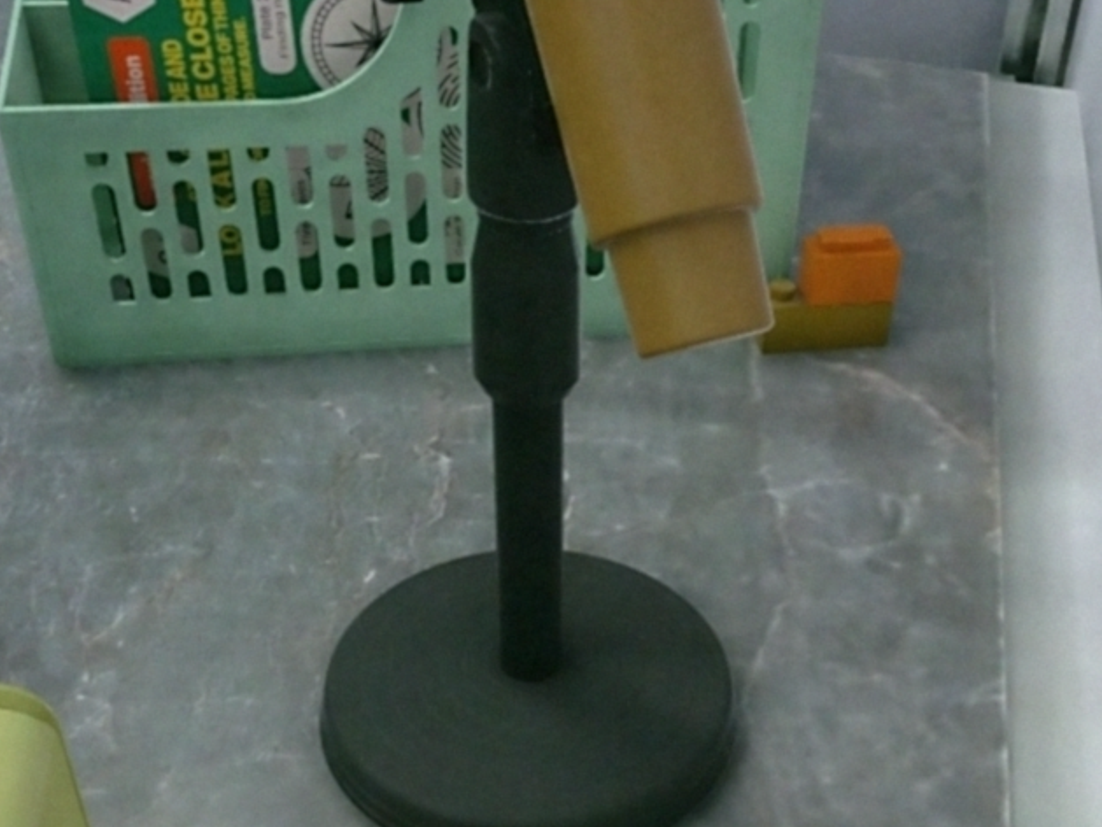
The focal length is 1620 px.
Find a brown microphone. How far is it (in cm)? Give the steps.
Location: (631, 139)
Edge pixels: (567, 162), (746, 118)
Size in the image = sqrt((746 - 567)^2 + (162 - 118)^2) = 184 px
Actual size ≈ 3.1 cm
Depth = focal length * actual size / size in the image = 1620 * 3.1 / 184 = 27.3 cm
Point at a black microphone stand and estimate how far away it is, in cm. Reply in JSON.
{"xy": [631, 684], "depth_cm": 42.8}
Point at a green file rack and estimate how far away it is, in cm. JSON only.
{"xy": [81, 233], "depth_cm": 51.3}
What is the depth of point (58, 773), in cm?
18.2
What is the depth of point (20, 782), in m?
0.172
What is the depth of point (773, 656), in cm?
46.8
